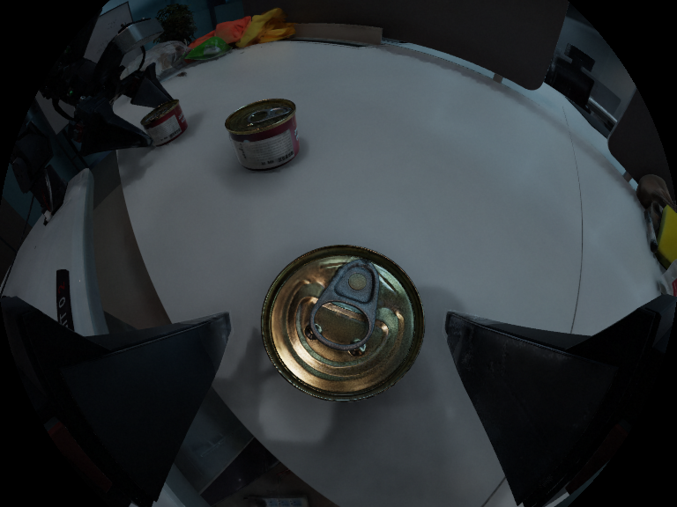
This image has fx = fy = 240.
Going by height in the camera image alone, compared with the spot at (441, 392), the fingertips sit higher.
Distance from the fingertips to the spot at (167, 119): 28.0 cm.
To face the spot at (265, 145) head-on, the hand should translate 4.9 cm to the left and 9.6 cm up.
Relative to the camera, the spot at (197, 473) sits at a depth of 18.9 cm.
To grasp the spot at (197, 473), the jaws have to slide left.
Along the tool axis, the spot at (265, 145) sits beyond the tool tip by 7.2 cm.
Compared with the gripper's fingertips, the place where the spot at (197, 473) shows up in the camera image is lower.
